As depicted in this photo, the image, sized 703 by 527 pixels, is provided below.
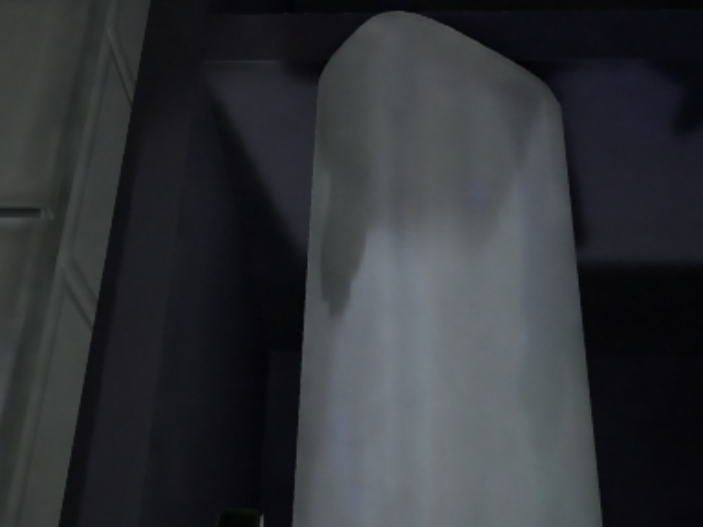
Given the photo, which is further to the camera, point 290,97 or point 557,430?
point 290,97

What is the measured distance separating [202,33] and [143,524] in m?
0.150

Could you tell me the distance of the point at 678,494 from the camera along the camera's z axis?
412 mm

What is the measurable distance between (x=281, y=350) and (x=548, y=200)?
22.9 centimetres

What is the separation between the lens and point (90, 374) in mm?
224

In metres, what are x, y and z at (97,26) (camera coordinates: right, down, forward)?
(-0.069, -0.064, 0.248)

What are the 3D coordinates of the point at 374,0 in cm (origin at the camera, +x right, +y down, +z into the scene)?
(1.4, -16.3, 57.3)

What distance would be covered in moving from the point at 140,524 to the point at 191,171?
0.339 ft

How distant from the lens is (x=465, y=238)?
224 mm

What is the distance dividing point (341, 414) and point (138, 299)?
6.8cm

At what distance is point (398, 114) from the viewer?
23.4 cm

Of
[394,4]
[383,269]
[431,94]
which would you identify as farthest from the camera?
[394,4]

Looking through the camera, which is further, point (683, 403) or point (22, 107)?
point (683, 403)

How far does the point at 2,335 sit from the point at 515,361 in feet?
0.380

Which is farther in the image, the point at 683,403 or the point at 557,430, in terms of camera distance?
the point at 683,403

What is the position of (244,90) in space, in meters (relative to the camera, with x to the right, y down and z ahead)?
(-0.034, -0.054, 0.287)

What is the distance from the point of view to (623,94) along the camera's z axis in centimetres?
28.5

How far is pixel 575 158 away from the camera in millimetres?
313

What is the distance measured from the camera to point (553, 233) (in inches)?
9.70

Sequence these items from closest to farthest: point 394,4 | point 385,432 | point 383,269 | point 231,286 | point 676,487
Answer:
point 385,432, point 383,269, point 231,286, point 676,487, point 394,4

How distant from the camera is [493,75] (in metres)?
0.259

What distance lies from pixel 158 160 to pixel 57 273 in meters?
0.058

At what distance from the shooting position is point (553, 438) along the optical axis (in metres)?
0.213
